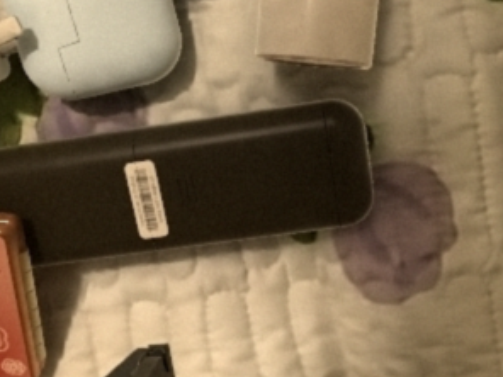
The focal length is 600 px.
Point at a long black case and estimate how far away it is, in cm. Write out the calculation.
Position in the image: (102, 182)
Edge pixels: (126, 129), (144, 252)
Apparent size = √((144 - 126)² + (252 - 129)²) = 124 px
Actual size ≈ 4.0 cm
Depth = focal length × actual size / apparent size = 600 × 4.0 / 124 = 19.4 cm
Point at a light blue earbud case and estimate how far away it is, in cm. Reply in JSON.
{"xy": [118, 36], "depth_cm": 18.7}
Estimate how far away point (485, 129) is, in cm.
19.5
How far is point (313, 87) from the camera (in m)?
0.204
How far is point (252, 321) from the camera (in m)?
0.220
